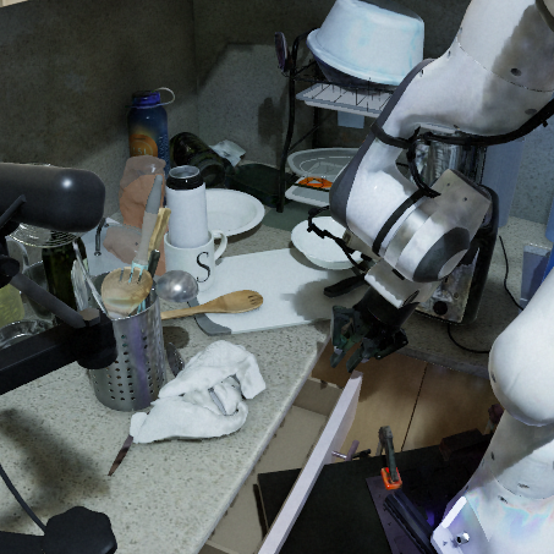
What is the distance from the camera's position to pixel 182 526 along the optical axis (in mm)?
693

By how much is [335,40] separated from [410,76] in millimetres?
614

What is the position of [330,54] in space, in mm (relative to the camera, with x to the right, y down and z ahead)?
(119, -453, 1144)

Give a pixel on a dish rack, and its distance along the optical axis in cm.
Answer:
(317, 197), 139.9 cm

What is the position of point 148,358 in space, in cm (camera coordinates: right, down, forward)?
(-18.1, 11.7, 81.5)

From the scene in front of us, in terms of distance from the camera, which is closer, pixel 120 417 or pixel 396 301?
pixel 396 301

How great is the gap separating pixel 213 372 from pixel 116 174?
68.3 centimetres

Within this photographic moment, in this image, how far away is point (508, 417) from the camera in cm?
60.8

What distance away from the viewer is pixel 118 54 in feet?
4.00

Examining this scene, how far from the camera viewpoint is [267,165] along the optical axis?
1566mm

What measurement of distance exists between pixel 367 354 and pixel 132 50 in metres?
0.88

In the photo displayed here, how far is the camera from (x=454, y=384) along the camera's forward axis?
1041mm

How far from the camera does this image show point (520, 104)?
496 mm

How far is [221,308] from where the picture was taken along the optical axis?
104.7 centimetres

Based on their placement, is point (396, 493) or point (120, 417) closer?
point (396, 493)

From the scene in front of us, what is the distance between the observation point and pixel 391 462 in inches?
32.89

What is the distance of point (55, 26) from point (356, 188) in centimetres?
71.6
